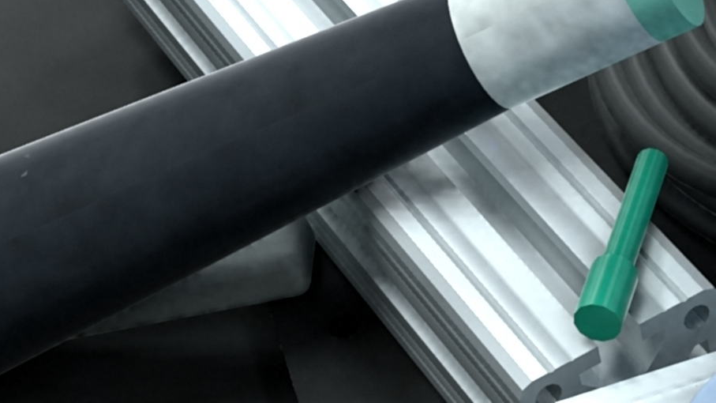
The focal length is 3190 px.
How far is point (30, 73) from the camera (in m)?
0.713
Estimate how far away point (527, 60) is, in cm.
54.9
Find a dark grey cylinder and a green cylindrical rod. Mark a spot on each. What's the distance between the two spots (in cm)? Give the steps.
Dark grey cylinder: pixel (364, 93), depth ≈ 55.7 cm
Green cylindrical rod: pixel (597, 291), depth ≈ 53.5 cm
Difference across the image ≈ 5.1 cm
Depth difference = 55.7 - 53.5 = 2.2 cm
Straight-line distance = sqrt(difference across the image^2 + depth difference^2) = sqrt(5.1^2 + 2.2^2) = 5.6 cm
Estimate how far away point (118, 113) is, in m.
0.583
